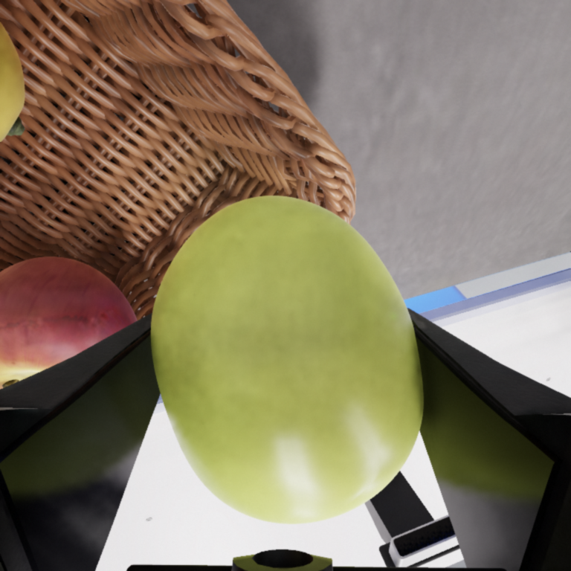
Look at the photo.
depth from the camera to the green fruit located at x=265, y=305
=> 8.9 cm.
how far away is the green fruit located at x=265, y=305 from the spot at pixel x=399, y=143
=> 20.6 cm.
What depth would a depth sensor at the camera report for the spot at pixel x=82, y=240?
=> 22.5 cm.
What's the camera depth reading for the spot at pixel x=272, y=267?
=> 9.3 cm.
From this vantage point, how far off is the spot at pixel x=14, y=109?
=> 14.4 cm.
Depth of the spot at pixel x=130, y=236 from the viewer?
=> 23.4 cm.
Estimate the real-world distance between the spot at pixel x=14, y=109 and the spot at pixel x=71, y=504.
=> 11.7 cm.
